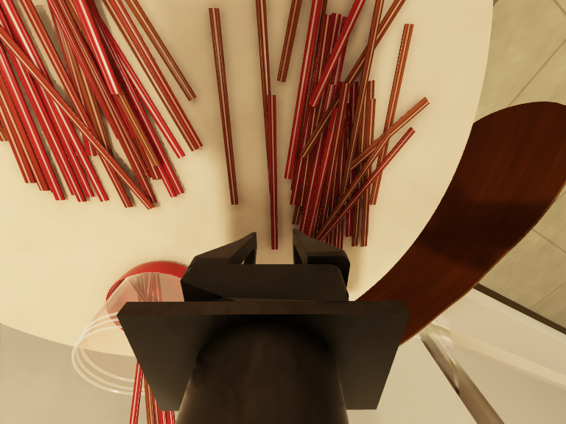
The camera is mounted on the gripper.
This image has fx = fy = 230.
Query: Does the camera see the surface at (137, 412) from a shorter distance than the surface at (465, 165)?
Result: Yep
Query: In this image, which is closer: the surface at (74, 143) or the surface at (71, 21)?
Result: The surface at (71, 21)
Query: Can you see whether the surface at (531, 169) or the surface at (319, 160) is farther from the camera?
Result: The surface at (531, 169)
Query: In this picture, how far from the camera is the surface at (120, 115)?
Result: Roughly 14.9 centimeters
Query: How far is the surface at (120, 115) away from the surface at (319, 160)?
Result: Roughly 13.9 centimeters
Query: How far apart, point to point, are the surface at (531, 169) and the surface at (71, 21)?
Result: Roughly 50.3 centimeters
